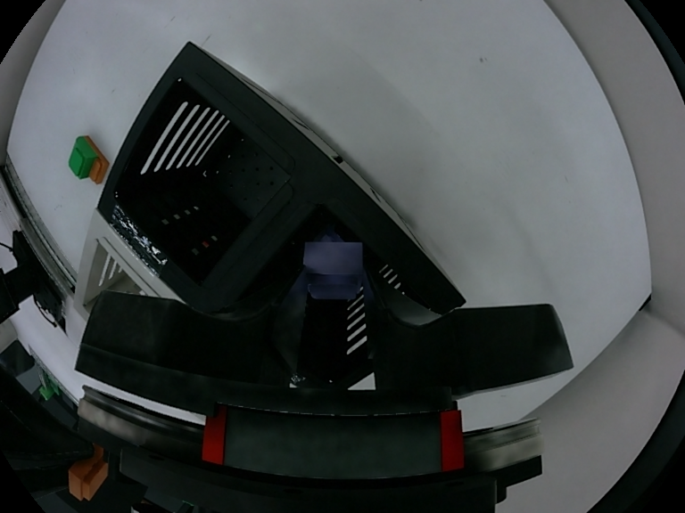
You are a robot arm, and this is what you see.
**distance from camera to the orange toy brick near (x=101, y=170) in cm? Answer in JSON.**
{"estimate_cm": 21.7}

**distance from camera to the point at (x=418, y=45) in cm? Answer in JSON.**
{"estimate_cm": 18.4}

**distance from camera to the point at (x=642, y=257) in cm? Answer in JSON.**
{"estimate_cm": 24.9}

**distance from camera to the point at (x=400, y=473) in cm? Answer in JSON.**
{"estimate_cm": 2.3}

